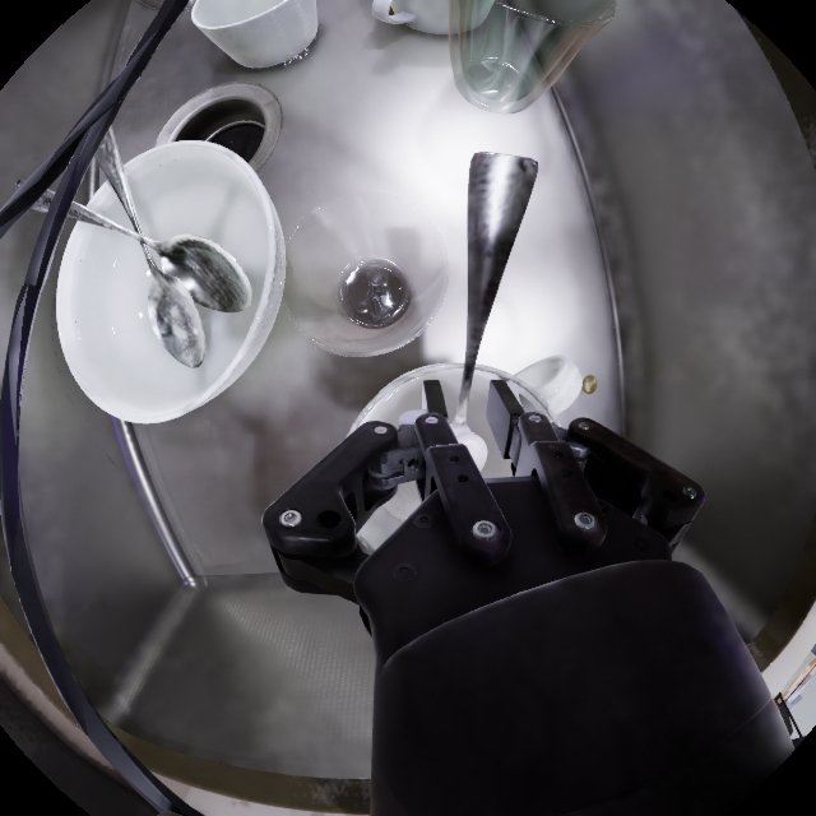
Aligning with the small silver spoon at 116,177. Lateral correction? Vertical correction? Tell me briefly.
Correction is 20.1 centimeters left and 13.9 centimeters up.
Aligning with the white bowl at 204,323. Lateral correction? Vertical correction? Tell me briefly.
Correction is 13.6 centimeters left and 3.9 centimeters up.
Aligning with the small glass at 366,300. Lateral correction? Vertical correction? Tell me briefly.
Correction is 4.9 centimeters left and 3.8 centimeters up.
